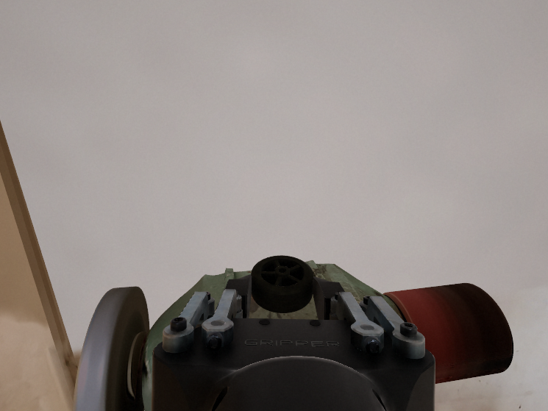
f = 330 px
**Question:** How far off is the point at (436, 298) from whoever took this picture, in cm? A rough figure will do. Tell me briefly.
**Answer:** That's 31 centimeters.

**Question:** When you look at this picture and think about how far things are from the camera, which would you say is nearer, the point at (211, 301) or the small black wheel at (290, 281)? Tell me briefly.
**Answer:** I'd say the point at (211, 301).

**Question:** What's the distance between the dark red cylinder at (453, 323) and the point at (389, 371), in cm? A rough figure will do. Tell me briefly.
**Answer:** About 23 centimeters.

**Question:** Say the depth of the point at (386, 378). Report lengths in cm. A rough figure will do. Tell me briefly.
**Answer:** 10 centimeters, roughly.

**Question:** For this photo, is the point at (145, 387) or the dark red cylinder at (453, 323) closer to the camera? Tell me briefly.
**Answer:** The point at (145, 387) is closer.

